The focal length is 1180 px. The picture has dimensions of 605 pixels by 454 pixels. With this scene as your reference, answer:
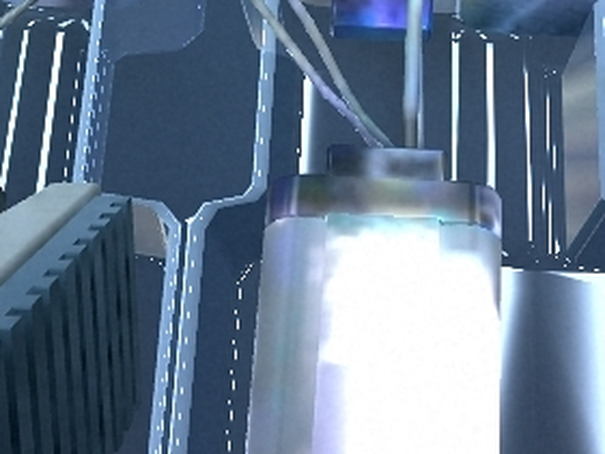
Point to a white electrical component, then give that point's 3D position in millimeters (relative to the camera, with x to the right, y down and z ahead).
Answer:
(420, 349), at (11, 12, 113)

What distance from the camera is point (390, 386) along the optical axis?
11.1 cm

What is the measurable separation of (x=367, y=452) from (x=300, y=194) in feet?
0.09

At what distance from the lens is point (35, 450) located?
2.91 inches

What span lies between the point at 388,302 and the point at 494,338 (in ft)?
0.04

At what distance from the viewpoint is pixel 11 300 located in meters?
0.07

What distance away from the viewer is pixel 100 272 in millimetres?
90

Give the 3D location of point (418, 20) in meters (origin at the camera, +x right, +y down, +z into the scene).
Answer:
(0.013, -0.023, 0.132)

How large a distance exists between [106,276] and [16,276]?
0.050 ft

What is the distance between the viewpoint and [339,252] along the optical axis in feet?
0.38

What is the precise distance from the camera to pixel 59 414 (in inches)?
3.07

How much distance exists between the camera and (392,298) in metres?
0.12

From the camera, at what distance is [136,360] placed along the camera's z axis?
0.10 m

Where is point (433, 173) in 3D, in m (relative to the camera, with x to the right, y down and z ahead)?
(0.013, -0.005, 0.119)

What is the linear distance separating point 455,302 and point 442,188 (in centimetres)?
1.2
